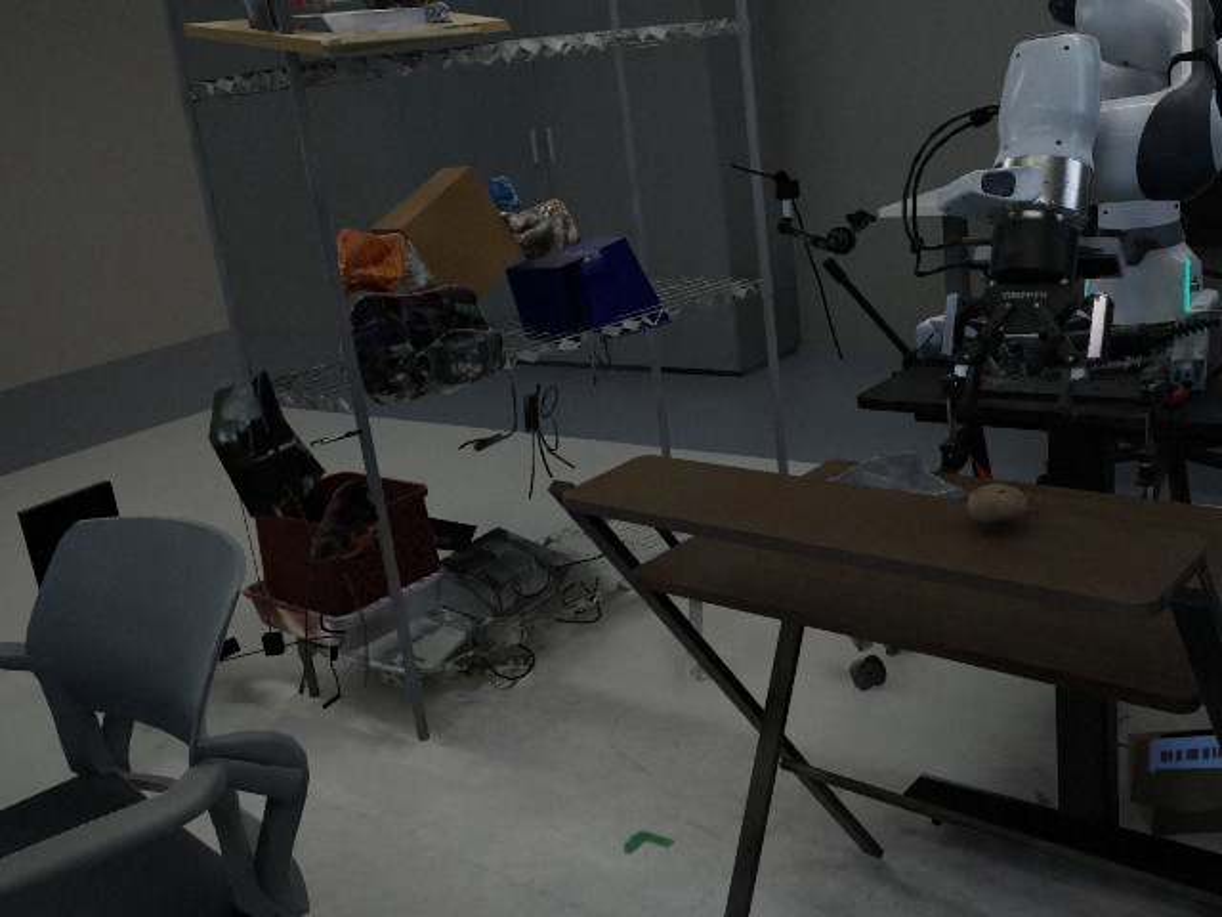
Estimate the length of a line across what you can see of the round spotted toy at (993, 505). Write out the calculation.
Physical size ≈ 4.9 cm
Edge pixels: (968, 505), (1026, 505)
Size in pixels = 1026 - 968 = 58 px
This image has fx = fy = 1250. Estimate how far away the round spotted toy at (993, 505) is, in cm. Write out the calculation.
Distance from the camera = focal length × physical size / size in pixels = 1250 × 4.9 / 58 = 105.6 cm
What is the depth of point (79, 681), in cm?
158.9
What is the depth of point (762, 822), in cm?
167.6
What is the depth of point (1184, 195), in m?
1.14
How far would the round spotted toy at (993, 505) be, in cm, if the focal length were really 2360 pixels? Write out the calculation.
Distance from the camera = focal length × physical size / size in pixels = 2360 × 4.9 / 58 = 199.4 cm
